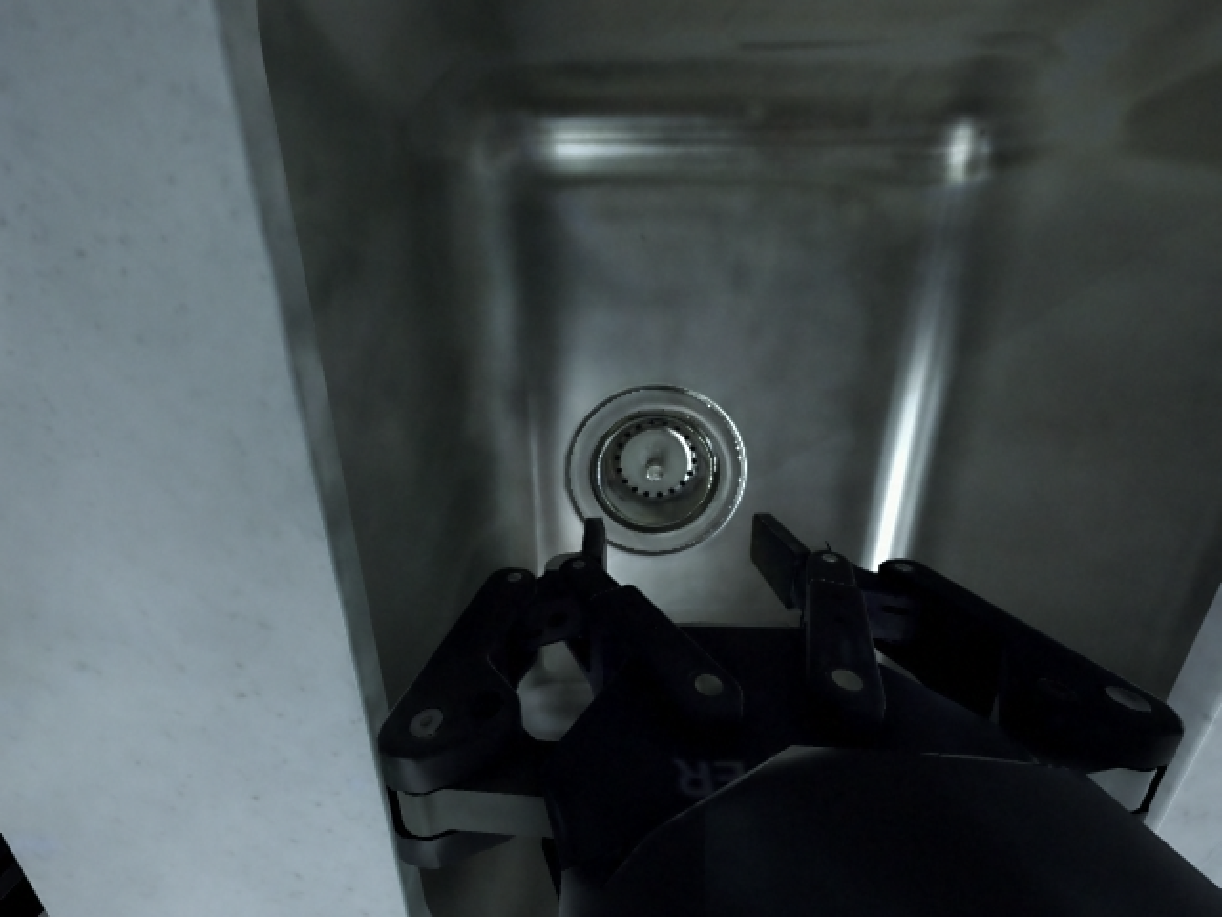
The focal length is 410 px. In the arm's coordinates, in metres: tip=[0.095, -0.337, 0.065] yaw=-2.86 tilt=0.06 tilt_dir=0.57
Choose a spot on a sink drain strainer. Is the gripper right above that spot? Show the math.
Sink drain strainer: at (663, 488)
Going straight down, the gripper lands at: (652, 454)
Error right in the image ≈ 0.008 m
Error up in the image ≈ -0.025 m
Image right, in the arm's axes = (cos(yaw), sin(yaw)) = (cos(-2.86), sin(-2.86)) = (-0.961, -0.278)
Image up, in the arm's axes = (-sin(yaw), cos(yaw)) = (0.278, -0.961)
Move = error right × image right + error up × image up = 0.008 × (-0.961, -0.278) + (-0.025) × (0.278, -0.961) = (-0.015, 0.022) m
Goal = tip + move = (0.095, -0.337) + (-0.015, 0.022) = (0.080, -0.315) m
Distance to move = √((-0.015)² + 0.022²) = 0.027 m
Lined up (within 0.02 m)? 0.027 ≥ 0.02, so no
